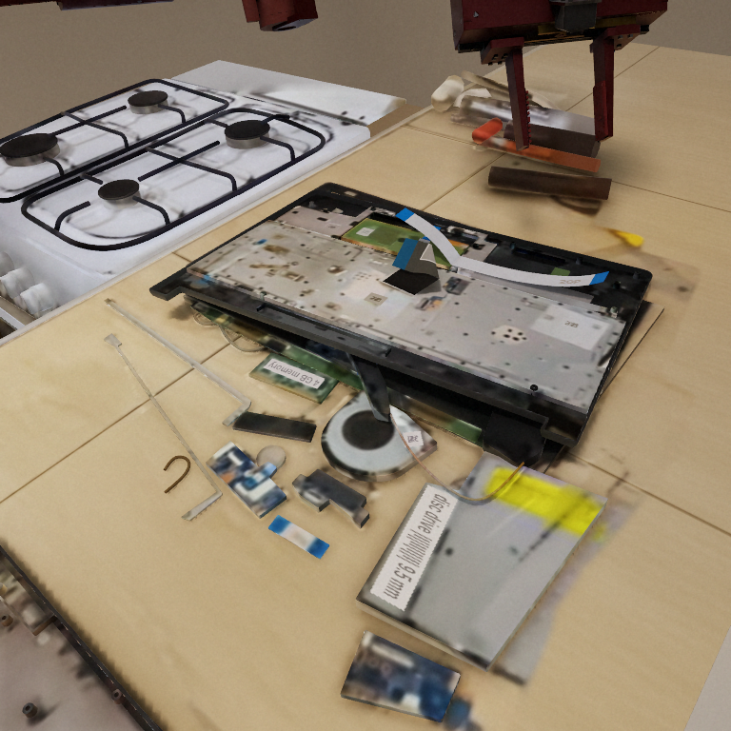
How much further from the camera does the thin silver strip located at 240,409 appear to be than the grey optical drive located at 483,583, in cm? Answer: Roughly 12.0 cm.
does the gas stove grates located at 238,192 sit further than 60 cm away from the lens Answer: Yep.
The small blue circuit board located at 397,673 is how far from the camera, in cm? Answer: Roughly 31.3 cm.
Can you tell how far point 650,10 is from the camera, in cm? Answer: Roughly 48.0 cm.
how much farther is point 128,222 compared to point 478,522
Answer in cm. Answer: Roughly 49.2 cm.
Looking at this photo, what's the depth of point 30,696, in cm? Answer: Roughly 31.1 cm.
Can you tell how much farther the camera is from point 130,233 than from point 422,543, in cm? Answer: Roughly 47.6 cm.
